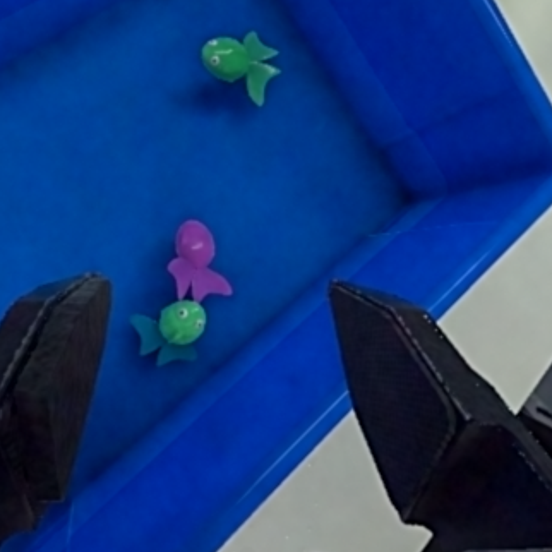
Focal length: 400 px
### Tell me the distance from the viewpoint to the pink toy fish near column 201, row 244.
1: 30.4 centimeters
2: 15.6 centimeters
2

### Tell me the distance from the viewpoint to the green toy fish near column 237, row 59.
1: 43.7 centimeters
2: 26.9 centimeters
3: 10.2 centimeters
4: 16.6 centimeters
4

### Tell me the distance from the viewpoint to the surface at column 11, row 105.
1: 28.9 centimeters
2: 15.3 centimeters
2

